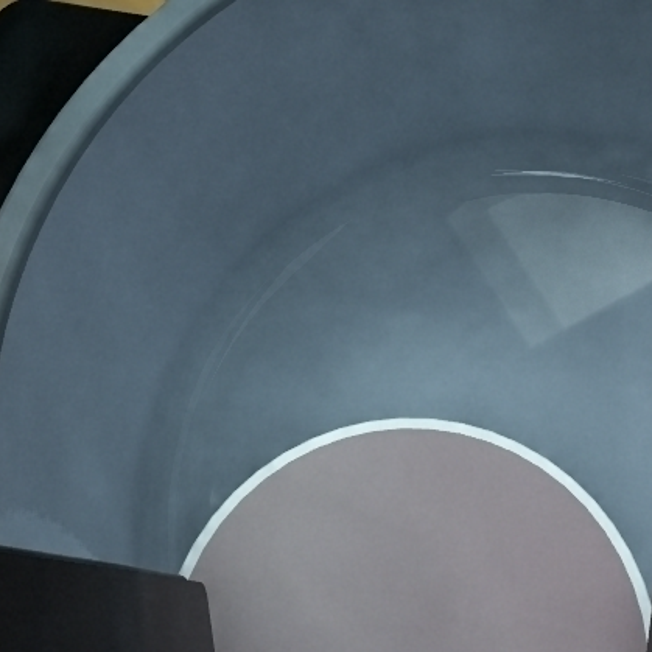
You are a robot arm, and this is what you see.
Q1. If the end effector wanted to touch the surface at column 52, row 246, how should it shift along each of its own axes?
A: right 4 cm, up 1 cm, forward 4 cm
B: left 4 cm, up 1 cm, forward 4 cm
A1. B

Q2. If the end effector wanted to touch the surface at column 175, row 97, how should it shift along each of its own axes?
A: left 3 cm, down 2 cm, forward 6 cm
B: left 3 cm, up 2 cm, forward 6 cm
C: right 3 cm, up 2 cm, forward 6 cm
D: right 3 cm, down 2 cm, forward 6 cm
A2. B

Q3. tool tip to the surface at column 497, row 550, distance please
A: 17 cm
B: 6 cm
C: 3 cm
D: 10 cm
A3. C

